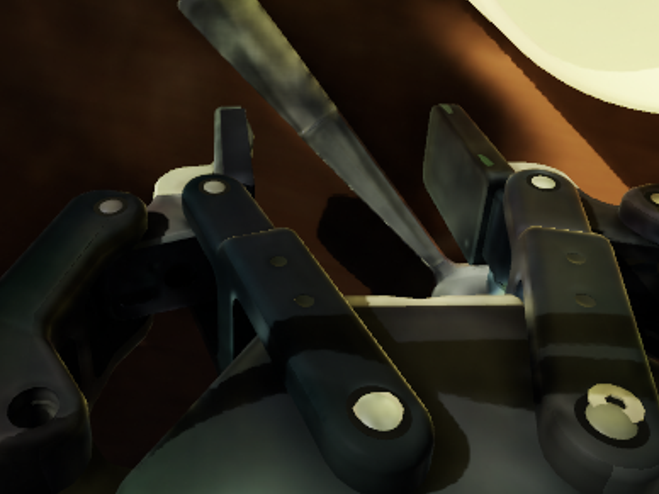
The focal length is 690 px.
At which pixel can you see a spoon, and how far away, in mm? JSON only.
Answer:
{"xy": [253, 43], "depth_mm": 159}

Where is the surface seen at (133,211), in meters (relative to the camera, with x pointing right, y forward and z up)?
(-0.034, 0.114, 0.007)

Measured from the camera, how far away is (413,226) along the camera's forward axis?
0.191m

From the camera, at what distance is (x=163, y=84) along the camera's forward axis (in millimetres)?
164

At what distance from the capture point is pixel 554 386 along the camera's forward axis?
0.085 metres

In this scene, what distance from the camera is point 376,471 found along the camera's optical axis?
7.5cm

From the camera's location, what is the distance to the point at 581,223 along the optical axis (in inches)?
4.77

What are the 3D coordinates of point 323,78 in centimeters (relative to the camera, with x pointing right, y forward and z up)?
(-0.3, 17.3, 4.4)

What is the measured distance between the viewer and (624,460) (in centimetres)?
7.8

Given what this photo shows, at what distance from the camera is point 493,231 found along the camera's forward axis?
14.2cm

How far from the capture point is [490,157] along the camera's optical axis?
145 mm
